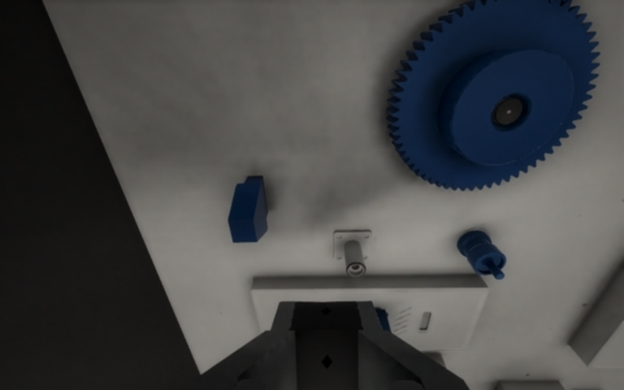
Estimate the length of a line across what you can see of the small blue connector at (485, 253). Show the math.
Physical size ≈ 1.3 cm
Edge pixels: (471, 265), (495, 246)
Size in pixels = √((495 − 471)² + (265 − 246)²) = 31 px
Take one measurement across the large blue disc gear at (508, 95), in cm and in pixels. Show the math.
Physical size ≈ 6.3 cm
Edge pixels: (394, 95), (591, 95)
Size in pixels = 591 − 394 = 197 px
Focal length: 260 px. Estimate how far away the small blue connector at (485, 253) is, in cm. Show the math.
Depth = focal length × physical size ÷ size in pixels = 260 × 1.3 ÷ 31 = 10.9 cm
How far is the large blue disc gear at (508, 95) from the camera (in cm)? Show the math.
Depth = focal length × physical size ÷ size in pixels = 260 × 6.3 ÷ 197 = 8.3 cm
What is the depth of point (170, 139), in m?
0.10
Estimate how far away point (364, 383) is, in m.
0.07
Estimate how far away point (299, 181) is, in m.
0.11
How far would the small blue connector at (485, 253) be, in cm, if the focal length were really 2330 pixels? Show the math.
Depth = focal length × physical size ÷ size in pixels = 2330 × 1.3 ÷ 31 = 97.7 cm
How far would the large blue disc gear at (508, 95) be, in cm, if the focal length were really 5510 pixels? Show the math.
Depth = focal length × physical size ÷ size in pixels = 5510 × 6.3 ÷ 197 = 176.2 cm
